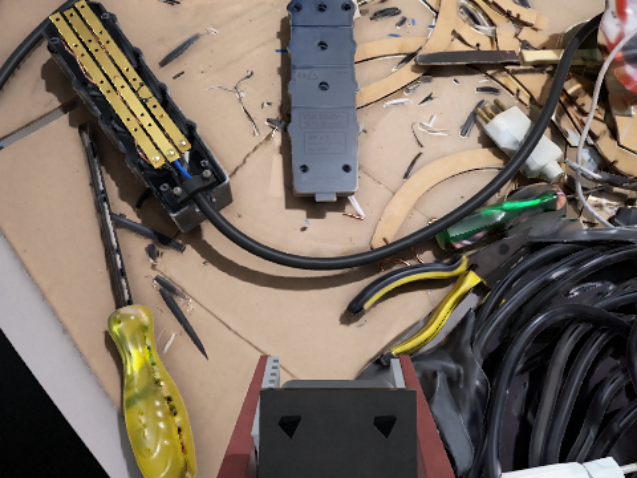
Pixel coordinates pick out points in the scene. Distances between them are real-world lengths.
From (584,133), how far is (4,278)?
41.0cm

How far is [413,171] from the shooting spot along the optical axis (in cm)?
37.1

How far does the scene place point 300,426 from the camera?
8.5 centimetres

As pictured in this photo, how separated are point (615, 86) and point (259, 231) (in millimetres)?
313

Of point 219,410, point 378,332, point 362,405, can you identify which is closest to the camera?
point 362,405

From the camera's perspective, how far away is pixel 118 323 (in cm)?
29.8

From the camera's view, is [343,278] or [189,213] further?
[343,278]

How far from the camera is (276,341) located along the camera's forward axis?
1.070ft

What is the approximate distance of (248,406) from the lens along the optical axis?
6.02 inches

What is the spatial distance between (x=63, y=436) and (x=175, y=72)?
0.604 m

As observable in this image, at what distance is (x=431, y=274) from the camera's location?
32.9 cm

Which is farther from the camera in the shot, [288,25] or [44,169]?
[288,25]

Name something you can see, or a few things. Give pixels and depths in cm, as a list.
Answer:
- green handled screwdriver (502, 213): 34.1 cm
- brass contact strips (90, 68): 33.2 cm
- curved tan strip (398, 44): 40.1 cm

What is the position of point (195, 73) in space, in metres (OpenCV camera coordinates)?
(-0.094, -0.126, 0.384)

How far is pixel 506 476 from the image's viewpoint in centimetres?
26.5

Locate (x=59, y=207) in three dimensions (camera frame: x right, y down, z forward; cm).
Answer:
(-17.6, -2.1, 34.4)

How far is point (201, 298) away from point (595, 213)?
28.5 centimetres

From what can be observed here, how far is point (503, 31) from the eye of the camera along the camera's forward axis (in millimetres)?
411
